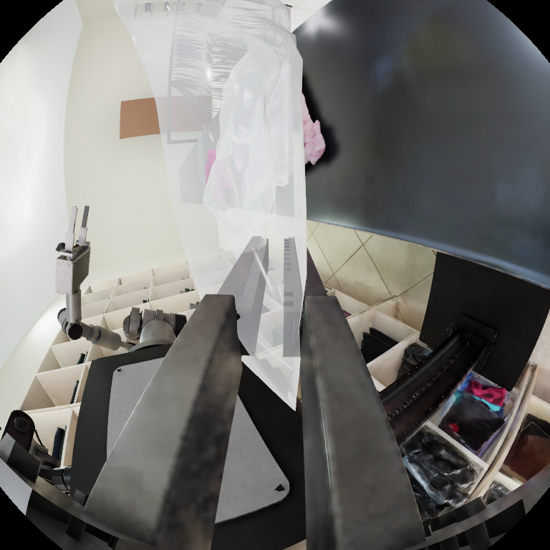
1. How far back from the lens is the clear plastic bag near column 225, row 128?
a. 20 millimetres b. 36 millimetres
b
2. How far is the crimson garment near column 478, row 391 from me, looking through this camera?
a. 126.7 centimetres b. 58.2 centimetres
b
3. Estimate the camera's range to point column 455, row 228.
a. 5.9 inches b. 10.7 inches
a
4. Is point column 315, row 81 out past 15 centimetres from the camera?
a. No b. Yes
b
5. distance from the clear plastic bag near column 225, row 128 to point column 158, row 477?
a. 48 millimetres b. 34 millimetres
a
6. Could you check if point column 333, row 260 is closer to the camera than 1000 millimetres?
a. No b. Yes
a
